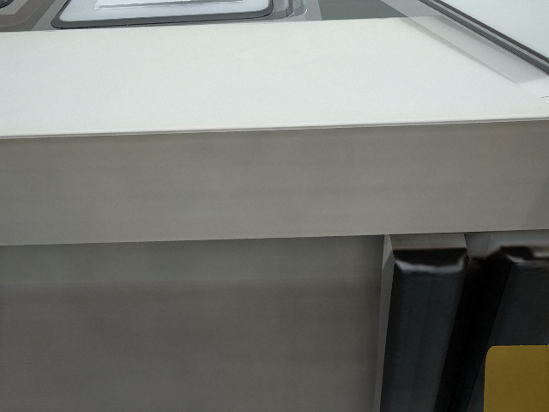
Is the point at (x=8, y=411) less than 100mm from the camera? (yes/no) No.
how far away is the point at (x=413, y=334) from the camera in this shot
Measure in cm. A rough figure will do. Approximately 15cm.
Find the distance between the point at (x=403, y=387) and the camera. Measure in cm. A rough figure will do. Approximately 16cm.
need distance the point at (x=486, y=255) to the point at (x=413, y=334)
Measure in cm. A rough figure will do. Approximately 3cm.
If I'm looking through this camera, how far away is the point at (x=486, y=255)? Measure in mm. Approximately 139mm.
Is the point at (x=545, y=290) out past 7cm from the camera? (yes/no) Yes.
